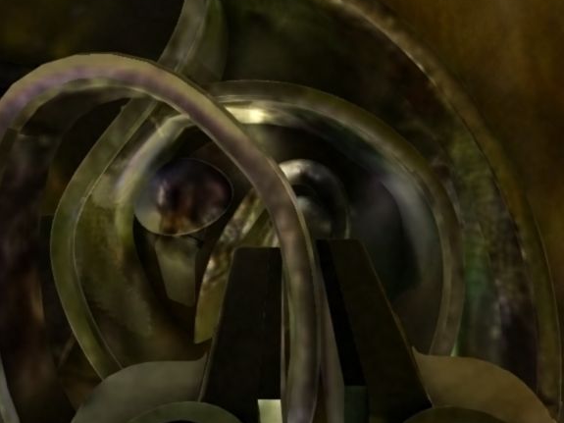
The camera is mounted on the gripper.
Question: is the point at <160, 113> closer than 11in to the camera
Answer: Yes

Question: is the point at <230, 253> closer than 8in to the camera
Answer: Yes

Question: is the dark rounded bulb @ <207, 196> closer than 3.3in to the camera
Answer: No

Question: is the point at <3, 410> closer than 5.7in to the camera
Answer: Yes

Question: is the point at <441, 196> closer than 2.3in to the camera
Answer: No

Question: is the point at <329, 39> closer than 10in to the camera
Answer: Yes

